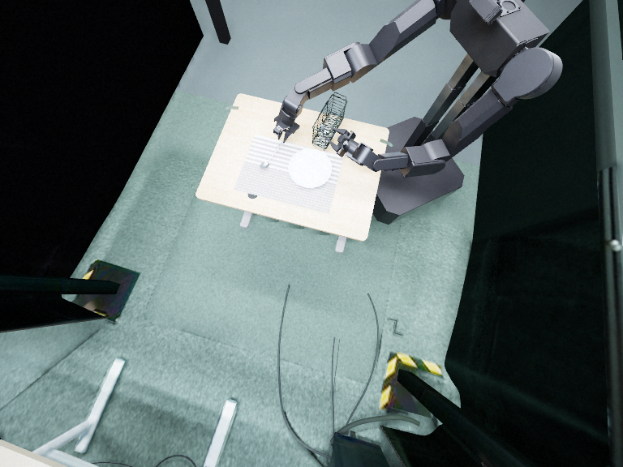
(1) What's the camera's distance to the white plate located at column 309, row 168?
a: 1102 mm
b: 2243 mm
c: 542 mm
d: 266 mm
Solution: a
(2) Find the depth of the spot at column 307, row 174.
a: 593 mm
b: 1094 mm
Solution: b
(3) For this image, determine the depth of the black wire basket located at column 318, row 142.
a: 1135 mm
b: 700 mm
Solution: a
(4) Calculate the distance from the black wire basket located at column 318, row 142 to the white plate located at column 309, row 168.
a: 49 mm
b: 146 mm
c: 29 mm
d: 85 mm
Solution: b
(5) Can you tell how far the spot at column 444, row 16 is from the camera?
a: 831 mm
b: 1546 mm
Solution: a
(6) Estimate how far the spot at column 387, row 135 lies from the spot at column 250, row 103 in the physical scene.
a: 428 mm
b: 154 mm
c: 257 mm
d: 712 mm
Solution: d
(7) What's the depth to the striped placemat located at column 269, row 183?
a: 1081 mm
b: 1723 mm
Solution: a
